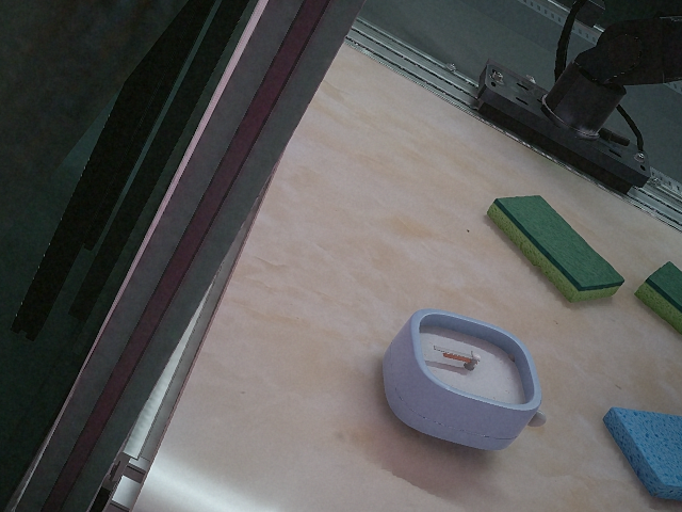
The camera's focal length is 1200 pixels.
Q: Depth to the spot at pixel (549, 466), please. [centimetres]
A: Approximately 80.7 cm
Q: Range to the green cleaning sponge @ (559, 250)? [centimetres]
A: Approximately 103.0 cm
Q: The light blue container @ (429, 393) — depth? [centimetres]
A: Approximately 73.8 cm
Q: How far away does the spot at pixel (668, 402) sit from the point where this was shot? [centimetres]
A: Approximately 95.6 cm
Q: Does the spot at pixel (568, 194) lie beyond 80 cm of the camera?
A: Yes
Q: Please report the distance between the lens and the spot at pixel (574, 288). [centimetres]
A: Approximately 100.1 cm
